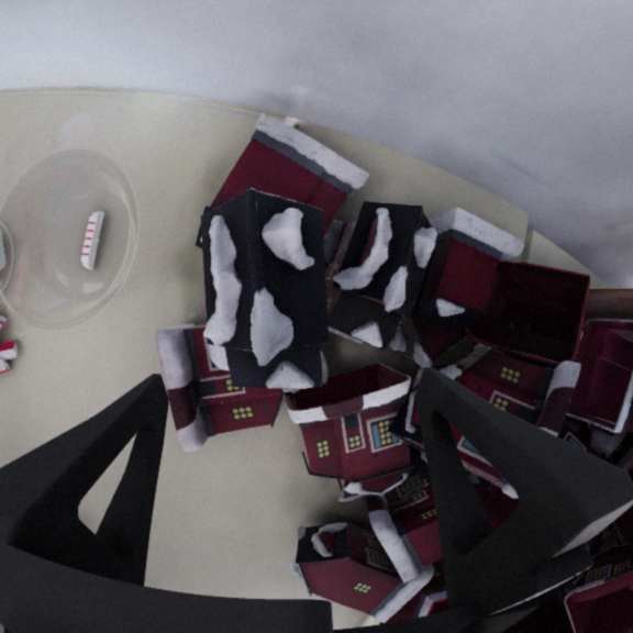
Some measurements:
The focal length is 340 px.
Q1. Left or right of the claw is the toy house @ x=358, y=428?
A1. right

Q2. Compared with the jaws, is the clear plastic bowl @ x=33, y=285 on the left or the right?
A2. left

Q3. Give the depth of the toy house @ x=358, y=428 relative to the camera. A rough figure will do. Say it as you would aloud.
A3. ten inches

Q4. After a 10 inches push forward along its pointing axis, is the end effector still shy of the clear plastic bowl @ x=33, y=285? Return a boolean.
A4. false

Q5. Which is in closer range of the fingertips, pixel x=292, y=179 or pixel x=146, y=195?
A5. pixel x=292, y=179

